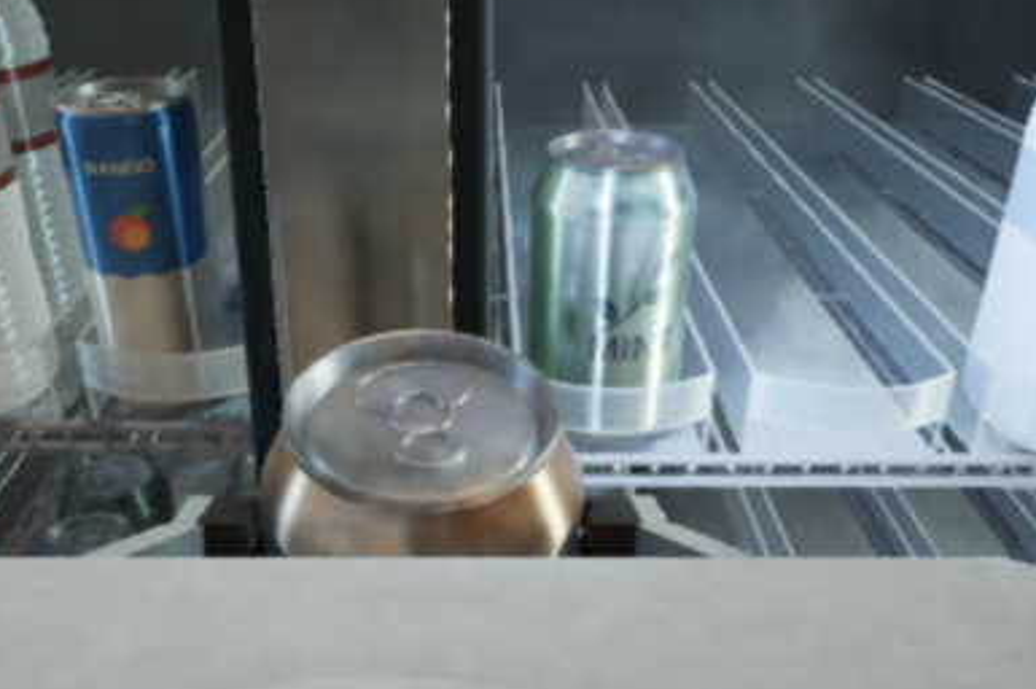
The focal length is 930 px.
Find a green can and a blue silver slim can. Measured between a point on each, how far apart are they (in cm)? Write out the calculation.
Green can: at (587, 310), depth: about 36.4 cm
Blue silver slim can: at (135, 308), depth: about 37.1 cm
Offset across the image: about 18.0 cm
Depth offset = 37.1 - 36.4 = 0.7 cm
Total distance = sqrt(offset across the image^2 + depth offset^2) = sqrt(18.0^2 + 0.7^2) = 18.0 cm
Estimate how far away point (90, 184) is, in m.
0.349
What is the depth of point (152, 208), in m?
0.355
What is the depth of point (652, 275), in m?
0.357
